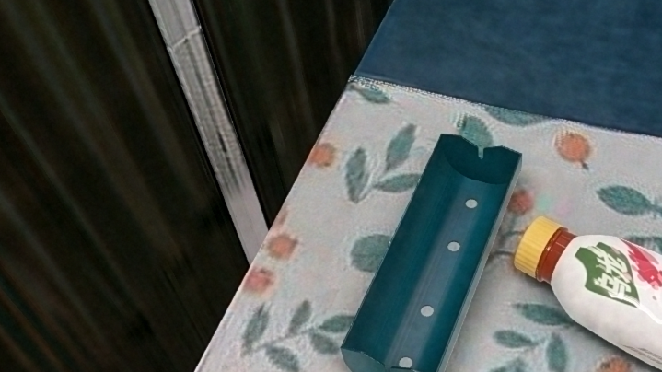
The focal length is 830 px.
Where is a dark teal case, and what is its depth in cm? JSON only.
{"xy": [457, 172], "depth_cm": 58.7}
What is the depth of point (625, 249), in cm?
47.7
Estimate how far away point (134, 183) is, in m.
0.94
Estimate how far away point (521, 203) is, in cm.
57.2
